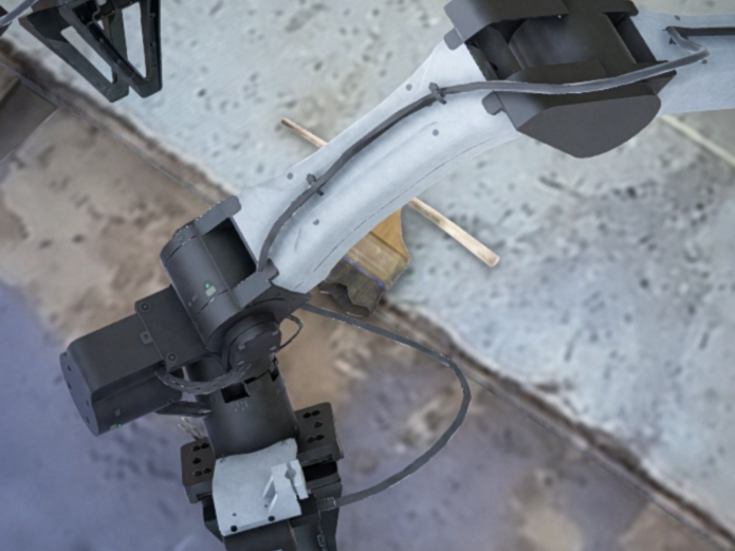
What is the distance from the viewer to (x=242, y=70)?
2.308m

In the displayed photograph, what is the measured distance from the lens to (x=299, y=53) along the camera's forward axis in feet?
7.588

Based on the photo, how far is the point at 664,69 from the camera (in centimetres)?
188.2

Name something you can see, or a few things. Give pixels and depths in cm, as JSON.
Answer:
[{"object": "thin wooden stick", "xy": [471, 243], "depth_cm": 224.5}]

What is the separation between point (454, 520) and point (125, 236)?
307 mm

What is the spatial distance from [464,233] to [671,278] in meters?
0.145

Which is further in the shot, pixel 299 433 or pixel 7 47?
pixel 7 47

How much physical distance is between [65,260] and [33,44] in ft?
0.544

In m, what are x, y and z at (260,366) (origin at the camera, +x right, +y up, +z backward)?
(-0.067, -0.057, -2.052)

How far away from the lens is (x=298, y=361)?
2230 millimetres

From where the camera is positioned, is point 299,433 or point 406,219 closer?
point 299,433

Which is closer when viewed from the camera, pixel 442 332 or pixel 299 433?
pixel 299 433

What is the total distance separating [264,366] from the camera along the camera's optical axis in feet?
6.739

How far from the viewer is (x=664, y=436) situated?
2.198 meters

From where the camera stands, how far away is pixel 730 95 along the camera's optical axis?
2.068 m

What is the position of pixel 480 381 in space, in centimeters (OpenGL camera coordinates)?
(7.7, -7.2, -221.7)

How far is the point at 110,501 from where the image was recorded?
7.190ft

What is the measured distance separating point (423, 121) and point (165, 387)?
249 mm
